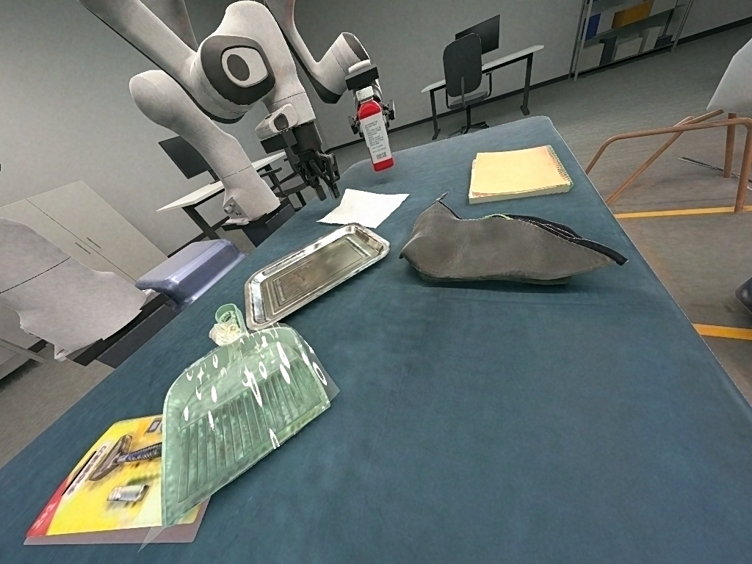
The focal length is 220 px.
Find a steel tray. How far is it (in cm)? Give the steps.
Location: (338, 258)
Edge pixels: (246, 309), (373, 232)
Size in pixels = √((373 − 246)² + (309 − 232)²) = 149 px
Real size ≈ 26.0 cm
Depth = focal length × real size ÷ size in pixels = 220 × 26.0 ÷ 149 = 38.4 cm
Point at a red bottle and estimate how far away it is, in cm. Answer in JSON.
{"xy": [383, 156], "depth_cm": 61.8}
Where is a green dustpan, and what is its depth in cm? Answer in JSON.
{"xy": [274, 360], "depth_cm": 24.4}
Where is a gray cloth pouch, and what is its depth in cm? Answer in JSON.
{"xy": [469, 252], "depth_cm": 29.0}
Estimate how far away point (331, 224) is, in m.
0.56
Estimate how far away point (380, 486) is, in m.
0.16
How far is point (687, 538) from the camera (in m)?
0.11
